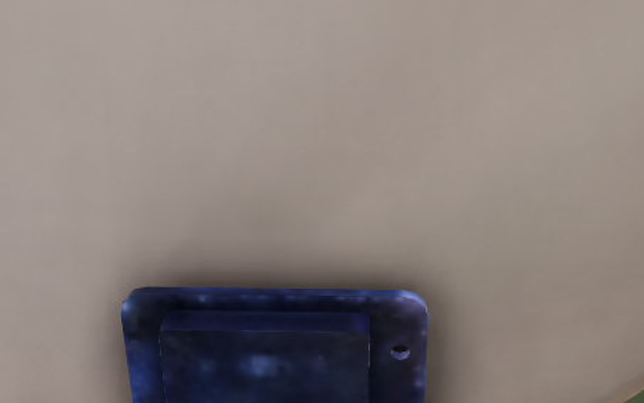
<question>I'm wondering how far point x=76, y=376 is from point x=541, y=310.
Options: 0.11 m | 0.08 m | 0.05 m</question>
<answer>0.05 m</answer>
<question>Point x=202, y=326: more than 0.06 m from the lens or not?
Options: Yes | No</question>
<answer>Yes</answer>
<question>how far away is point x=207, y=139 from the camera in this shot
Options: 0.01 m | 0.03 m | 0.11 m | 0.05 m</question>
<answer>0.11 m</answer>
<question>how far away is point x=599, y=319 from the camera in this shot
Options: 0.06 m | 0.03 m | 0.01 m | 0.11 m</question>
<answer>0.11 m</answer>
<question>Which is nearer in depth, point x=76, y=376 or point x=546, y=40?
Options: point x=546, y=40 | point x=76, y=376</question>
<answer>point x=546, y=40</answer>
